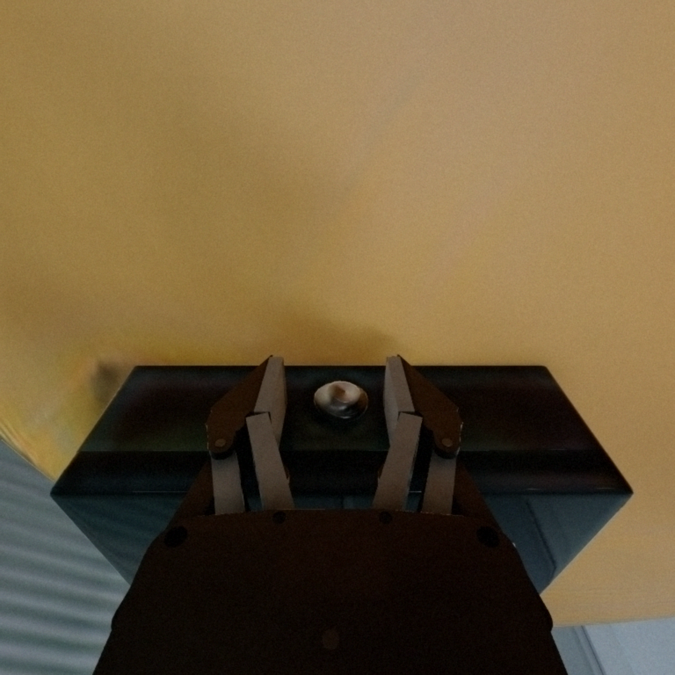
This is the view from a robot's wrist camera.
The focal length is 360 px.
depth to the point at 344,645 (centimeters) = 6
closer one (the point at 176,602, the point at 537,466) = point at 176,602
the point at 170,366 depth (centimeters) = 21
the point at 153,649 camera depth (centimeters) = 6
viewer distance to the point at 319,541 (centimeters) = 8
depth at the point at 562,468 (centimeters) = 16
d(the point at 176,602, the point at 537,466) (centimeters) = 15
